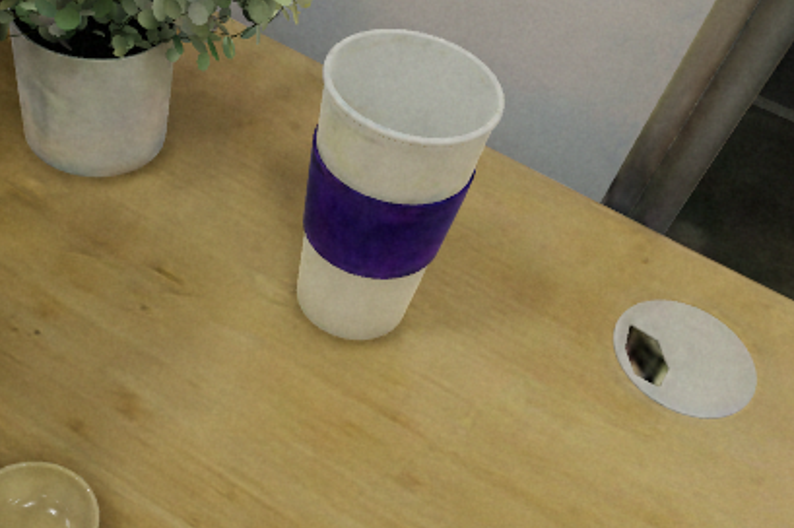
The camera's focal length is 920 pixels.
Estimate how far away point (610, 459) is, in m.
0.53
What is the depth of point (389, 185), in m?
0.44
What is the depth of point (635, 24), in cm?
62.0
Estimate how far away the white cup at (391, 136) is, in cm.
50.6
